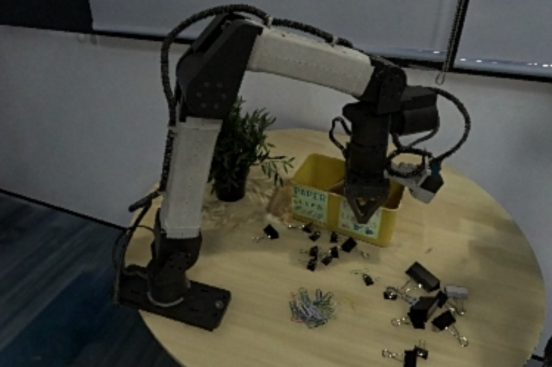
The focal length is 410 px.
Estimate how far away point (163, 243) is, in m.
0.588
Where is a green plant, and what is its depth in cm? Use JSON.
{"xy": [247, 139], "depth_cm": 81.3}
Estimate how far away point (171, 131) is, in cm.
54.1
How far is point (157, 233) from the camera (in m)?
0.615
